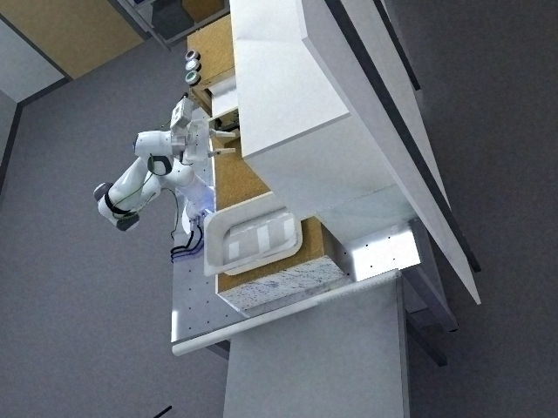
camera-to-white plastic tub seen at [255, 246] distance: 2.37 m
the spot at [438, 93] observed depth: 3.63 m
depth of the spot at [523, 117]: 3.25 m
point-to-point distance the spot at [277, 80]–the white plastic tub seen at [255, 246]: 0.77 m
the spot at [264, 22]-the spot at [241, 225] closer to camera: the spot at [264, 22]
measured depth of the spot at [507, 344]: 2.68 m
the spot at [277, 80] z-depth: 1.84 m
